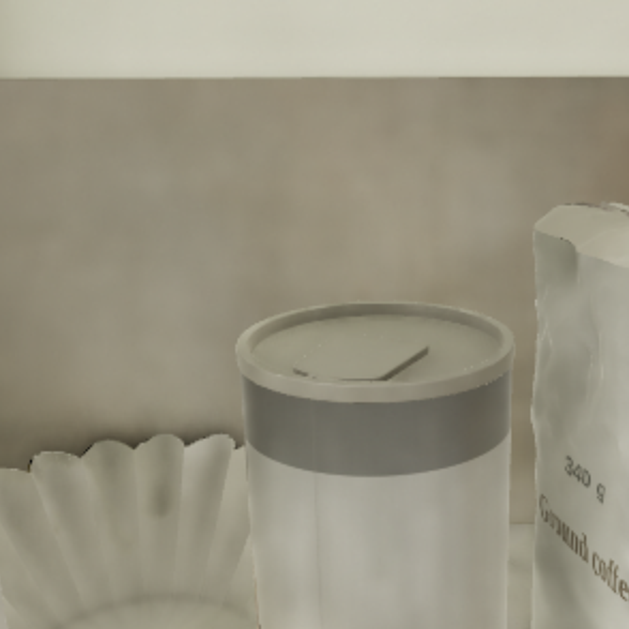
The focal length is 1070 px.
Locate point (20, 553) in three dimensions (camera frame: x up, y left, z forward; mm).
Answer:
(-108, 131, 500)

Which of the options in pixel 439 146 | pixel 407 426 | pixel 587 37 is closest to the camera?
pixel 587 37

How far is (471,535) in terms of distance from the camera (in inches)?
11.25

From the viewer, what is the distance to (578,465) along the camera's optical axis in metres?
0.34

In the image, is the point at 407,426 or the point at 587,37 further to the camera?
the point at 407,426

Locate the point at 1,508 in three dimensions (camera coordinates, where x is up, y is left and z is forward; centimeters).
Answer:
(-8.9, 14.2, 51.2)

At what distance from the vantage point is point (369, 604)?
283mm

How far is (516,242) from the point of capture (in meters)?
0.52

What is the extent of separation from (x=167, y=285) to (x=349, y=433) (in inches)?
10.83

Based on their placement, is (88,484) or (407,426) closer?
(407,426)

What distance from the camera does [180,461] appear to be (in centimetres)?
53.4

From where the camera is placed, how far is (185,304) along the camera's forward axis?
53.3 cm

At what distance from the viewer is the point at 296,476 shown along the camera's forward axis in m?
0.28

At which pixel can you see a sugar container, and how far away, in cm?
(407, 493), 27.4 cm

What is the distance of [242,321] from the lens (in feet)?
1.75

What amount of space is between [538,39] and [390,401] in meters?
0.10

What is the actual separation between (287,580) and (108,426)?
27.6 centimetres

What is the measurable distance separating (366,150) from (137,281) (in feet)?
0.41
